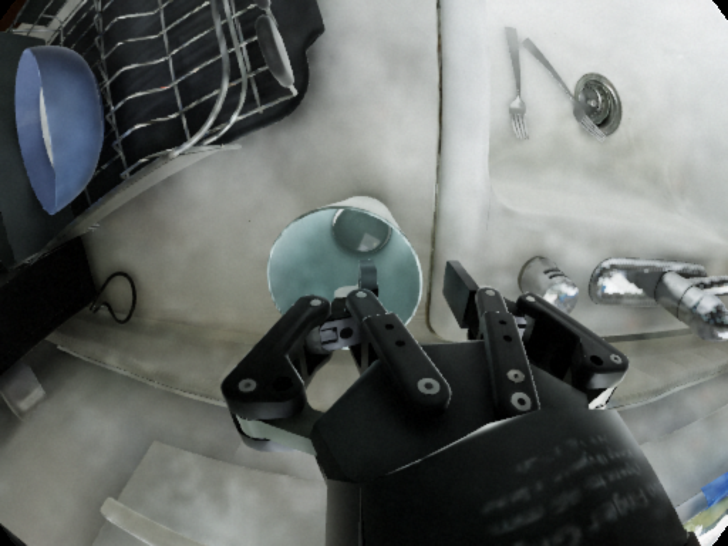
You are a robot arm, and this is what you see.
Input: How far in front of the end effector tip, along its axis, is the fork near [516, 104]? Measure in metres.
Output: 0.278 m.
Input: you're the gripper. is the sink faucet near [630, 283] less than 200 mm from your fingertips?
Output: No
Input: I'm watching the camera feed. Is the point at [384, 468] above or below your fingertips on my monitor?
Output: The point at [384, 468] appears below the fingertips in the 2D image.
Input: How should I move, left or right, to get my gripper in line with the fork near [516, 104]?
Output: right
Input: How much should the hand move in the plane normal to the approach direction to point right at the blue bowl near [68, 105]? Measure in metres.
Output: It's 0.248 m to the left and 0.134 m up in the gripper's frame.
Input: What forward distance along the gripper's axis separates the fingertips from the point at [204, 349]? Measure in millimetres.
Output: Looks like 126 mm.
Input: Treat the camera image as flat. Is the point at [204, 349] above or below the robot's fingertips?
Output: The point at [204, 349] appears below the robot's fingertips in the camera image.
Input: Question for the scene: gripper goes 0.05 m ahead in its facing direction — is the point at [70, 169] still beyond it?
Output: No
